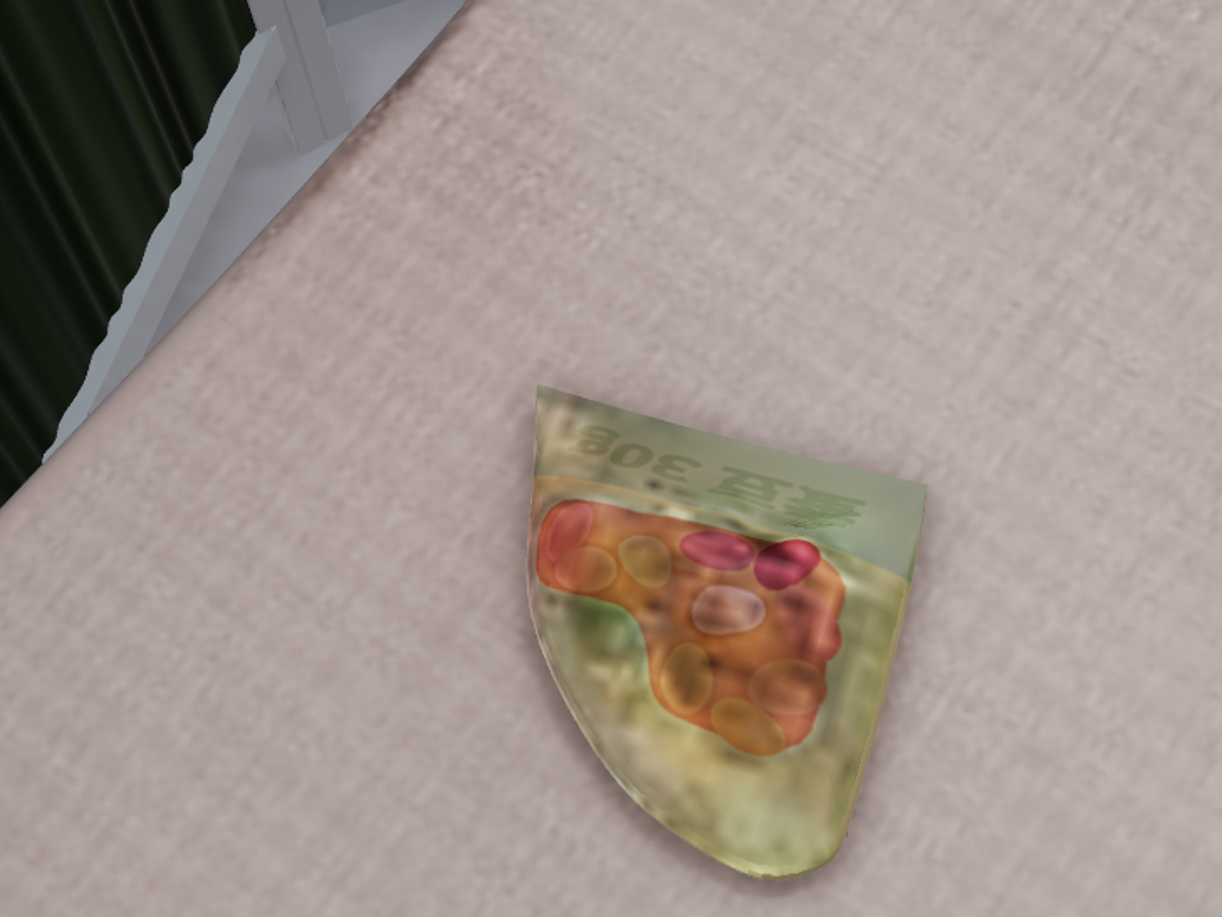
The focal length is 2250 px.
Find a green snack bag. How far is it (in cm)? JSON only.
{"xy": [747, 734], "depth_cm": 47.7}
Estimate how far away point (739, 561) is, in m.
0.49
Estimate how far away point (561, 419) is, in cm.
51.9
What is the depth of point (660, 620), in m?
0.49
